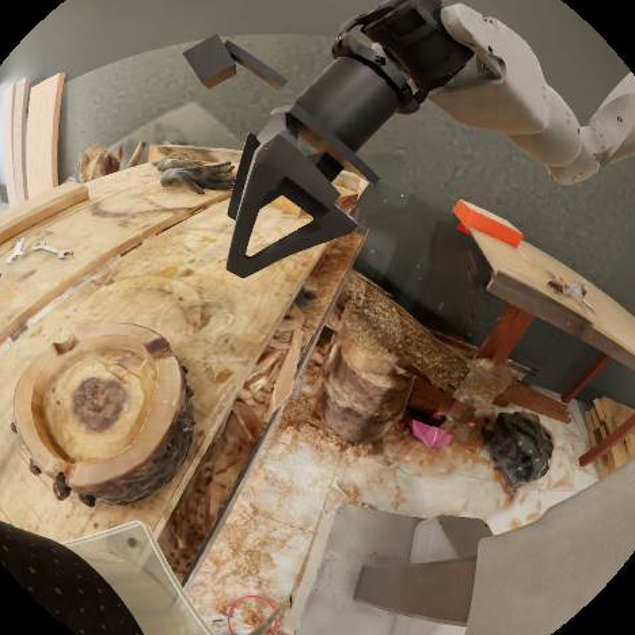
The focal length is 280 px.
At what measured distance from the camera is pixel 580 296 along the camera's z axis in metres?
0.66

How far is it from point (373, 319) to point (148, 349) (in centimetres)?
72.8

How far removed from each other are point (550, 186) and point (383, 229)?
3.171ft

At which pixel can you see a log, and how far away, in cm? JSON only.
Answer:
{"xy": [381, 338], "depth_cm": 83.9}

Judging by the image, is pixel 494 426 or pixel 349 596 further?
pixel 494 426

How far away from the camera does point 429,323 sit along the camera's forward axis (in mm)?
1630

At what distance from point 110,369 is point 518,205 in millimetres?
1599

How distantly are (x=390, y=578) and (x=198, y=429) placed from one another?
596mm

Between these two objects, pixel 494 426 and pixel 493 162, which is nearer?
pixel 493 162

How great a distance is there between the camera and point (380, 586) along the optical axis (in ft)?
1.35

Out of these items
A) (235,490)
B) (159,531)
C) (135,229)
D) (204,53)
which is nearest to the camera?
(204,53)

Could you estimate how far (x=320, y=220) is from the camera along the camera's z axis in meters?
0.14

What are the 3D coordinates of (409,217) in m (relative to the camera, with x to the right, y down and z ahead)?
(0.472, -0.510, 1.298)

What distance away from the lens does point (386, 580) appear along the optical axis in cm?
41.4

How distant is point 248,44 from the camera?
0.90m

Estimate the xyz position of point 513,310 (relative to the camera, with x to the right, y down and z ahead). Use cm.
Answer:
(62.3, -2.1, 72.2)

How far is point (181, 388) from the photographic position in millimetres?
165

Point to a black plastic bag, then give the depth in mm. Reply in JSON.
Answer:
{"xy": [518, 434], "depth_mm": 1030}

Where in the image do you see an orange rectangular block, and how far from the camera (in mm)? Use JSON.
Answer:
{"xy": [505, 231], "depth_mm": 886}

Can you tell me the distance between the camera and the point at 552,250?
1.10 m

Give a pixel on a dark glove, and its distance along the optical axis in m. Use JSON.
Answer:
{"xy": [217, 178], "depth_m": 0.643}
